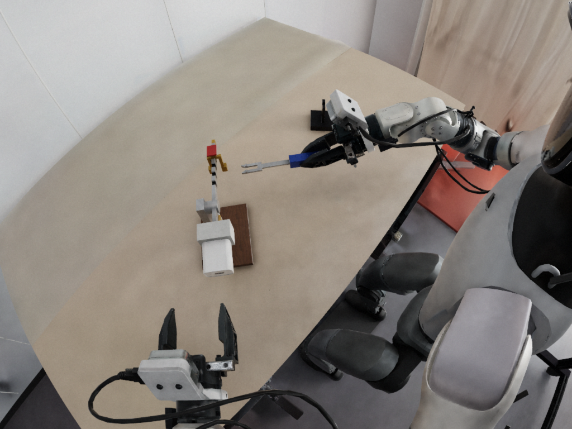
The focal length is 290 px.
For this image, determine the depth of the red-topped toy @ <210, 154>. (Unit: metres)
Approximately 0.453 metres
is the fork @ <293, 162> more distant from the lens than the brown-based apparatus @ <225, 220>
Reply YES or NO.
YES
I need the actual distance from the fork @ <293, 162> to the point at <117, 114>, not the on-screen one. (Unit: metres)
Approximately 0.615 metres
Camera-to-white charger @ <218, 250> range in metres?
Approximately 0.386 metres
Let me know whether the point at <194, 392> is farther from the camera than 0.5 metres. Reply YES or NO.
NO
